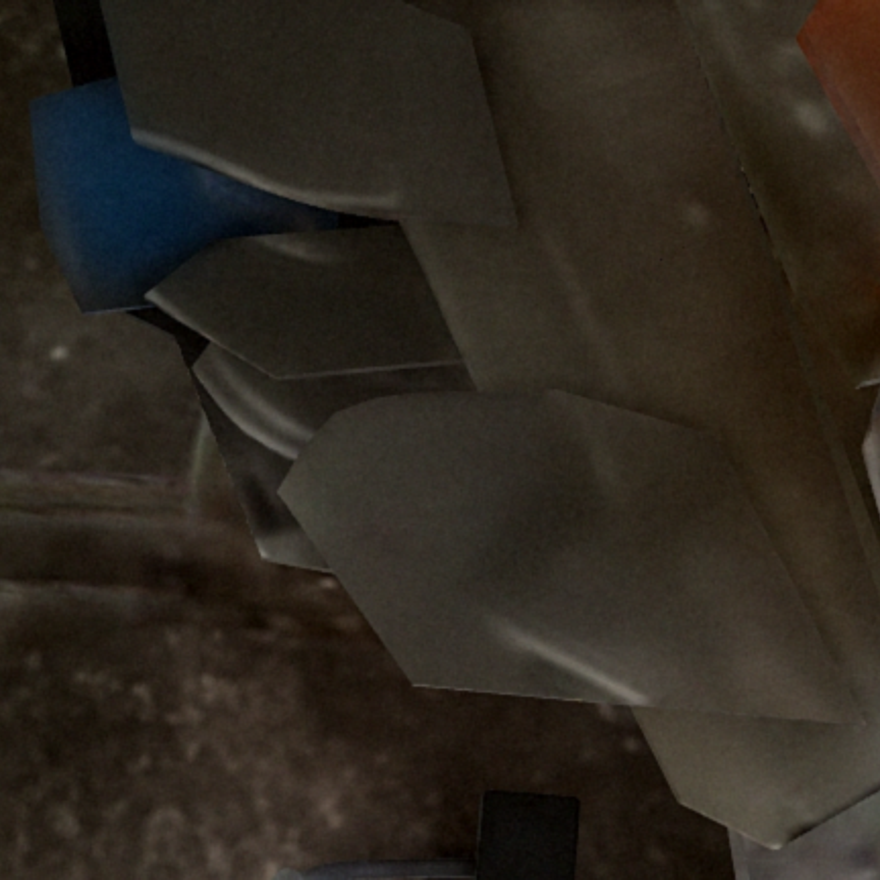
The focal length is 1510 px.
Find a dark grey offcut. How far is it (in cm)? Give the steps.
Position in the image: (638, 555)
Edges: (299, 522), (781, 564)
Size in the image = sqrt((781 - 299)^2 + (564 - 522)^2) = 484 px
Physical size ≈ 10.2 cm
Distance = focal length * physical size / size in the image = 1510 * 10.2 / 484 = 31.8 cm
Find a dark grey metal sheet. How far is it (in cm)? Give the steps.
Position in the image: (383, 298)
Edges: (296, 232), (308, 376)
Size in the image = sqrt((308 - 296)^2 + (376 - 232)^2) = 144 px
Physical size ≈ 3.5 cm
Distance = focal length * physical size / size in the image = 1510 * 3.5 / 144 = 36.7 cm
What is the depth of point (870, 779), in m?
0.316
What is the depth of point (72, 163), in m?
0.352
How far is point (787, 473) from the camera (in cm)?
32.7
